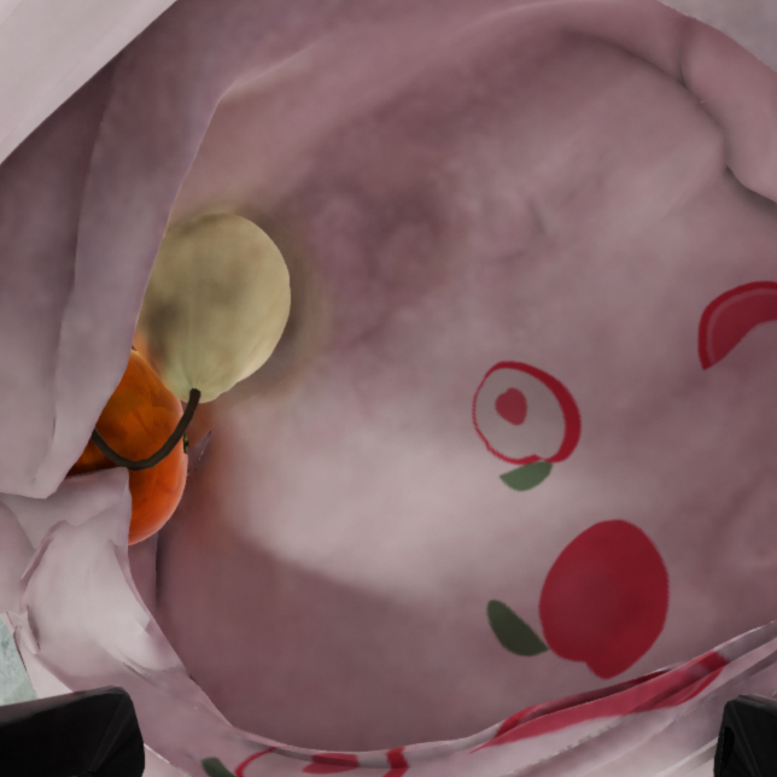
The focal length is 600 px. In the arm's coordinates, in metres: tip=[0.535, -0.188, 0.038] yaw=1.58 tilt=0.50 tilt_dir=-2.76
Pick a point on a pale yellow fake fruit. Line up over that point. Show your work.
Pale yellow fake fruit: pixel (197, 290)
Going straight down, the gripper lands at: (503, 678)
Error right in the picture ≈ -0.086 m
Error up in the picture ≈ 0.114 m
Picture right, in the arm's axes = (cos(yaw), sin(yaw)) = (cos(1.58), sin(1.58)) = (-0.009, 1.000)
Picture up, in the arm's axes = (-sin(yaw), cos(yaw)) = (-1.000, -0.009)
Move = error right · picture right + error up · picture up = -0.086 · (-0.009, 1.000) + 0.114 · (-1.000, -0.009) = (-0.113, -0.087) m
New position = tip + move = (0.535, -0.188) + (-0.113, -0.087) = (0.422, -0.275) m
Distance to move = √((-0.113)² + (-0.087)²) = 0.143 m
Lined up before the move (within 0.02 m)? 0.143 ≥ 0.02, so no
